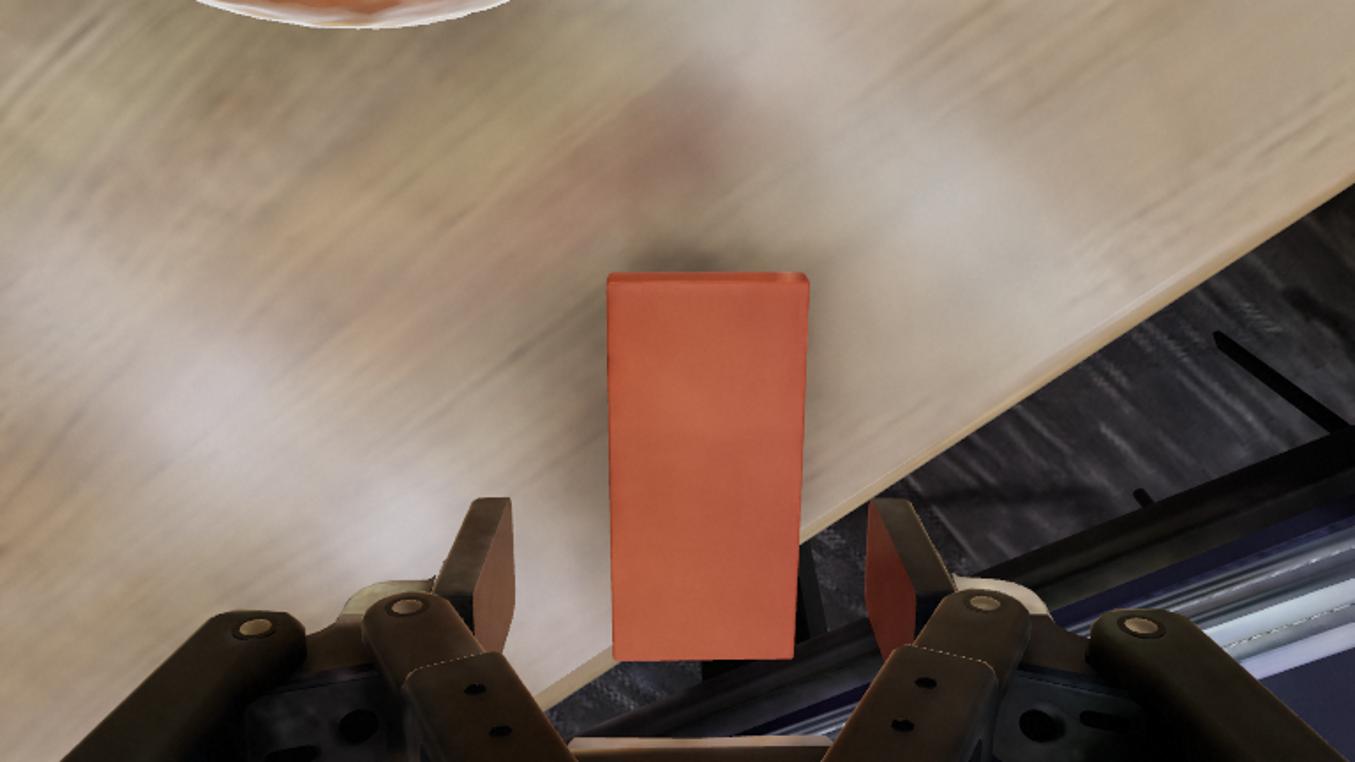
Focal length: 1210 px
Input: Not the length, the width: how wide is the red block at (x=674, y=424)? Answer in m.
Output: 0.036 metres.
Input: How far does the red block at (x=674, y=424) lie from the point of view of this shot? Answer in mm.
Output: 223 millimetres.
